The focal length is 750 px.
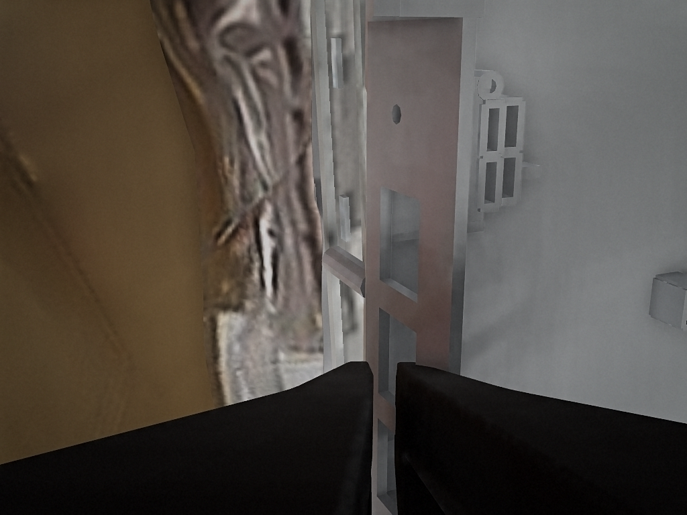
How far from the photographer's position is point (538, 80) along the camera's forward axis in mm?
124

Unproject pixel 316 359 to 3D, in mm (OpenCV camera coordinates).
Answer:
(-7, 28, 205)

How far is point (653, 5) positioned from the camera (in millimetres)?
129

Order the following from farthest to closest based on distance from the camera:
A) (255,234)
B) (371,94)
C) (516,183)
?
(255,234), (516,183), (371,94)

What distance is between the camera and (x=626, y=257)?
142 mm

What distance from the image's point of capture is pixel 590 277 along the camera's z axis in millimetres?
140

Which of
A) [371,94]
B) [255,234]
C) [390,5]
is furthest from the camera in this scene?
[255,234]

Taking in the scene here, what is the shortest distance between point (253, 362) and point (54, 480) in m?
0.189

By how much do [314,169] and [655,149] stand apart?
0.344ft

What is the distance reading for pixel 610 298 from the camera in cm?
14.3

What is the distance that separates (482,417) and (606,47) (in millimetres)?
99

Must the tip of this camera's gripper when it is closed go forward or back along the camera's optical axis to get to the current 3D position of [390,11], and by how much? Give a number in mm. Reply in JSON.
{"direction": "back", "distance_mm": 30}

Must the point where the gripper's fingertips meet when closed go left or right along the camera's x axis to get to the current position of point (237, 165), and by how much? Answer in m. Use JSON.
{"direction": "left", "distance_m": 0.033}

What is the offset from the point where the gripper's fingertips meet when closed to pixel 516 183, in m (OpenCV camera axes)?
(0.021, -0.031, 0.014)

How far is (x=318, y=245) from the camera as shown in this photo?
195 millimetres

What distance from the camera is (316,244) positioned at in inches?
7.69

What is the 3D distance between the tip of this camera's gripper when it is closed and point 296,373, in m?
0.112

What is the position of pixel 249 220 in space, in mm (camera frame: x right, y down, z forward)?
(-26, -10, 206)

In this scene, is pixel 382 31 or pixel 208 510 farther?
pixel 382 31

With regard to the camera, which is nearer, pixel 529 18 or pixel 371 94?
pixel 371 94

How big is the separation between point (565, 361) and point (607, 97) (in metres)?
0.049

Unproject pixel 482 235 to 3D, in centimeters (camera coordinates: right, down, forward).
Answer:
(2.4, -0.4, 12.8)

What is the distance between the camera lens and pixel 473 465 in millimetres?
50

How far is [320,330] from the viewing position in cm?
20.0

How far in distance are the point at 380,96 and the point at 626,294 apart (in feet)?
0.255

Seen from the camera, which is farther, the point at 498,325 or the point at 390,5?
the point at 498,325
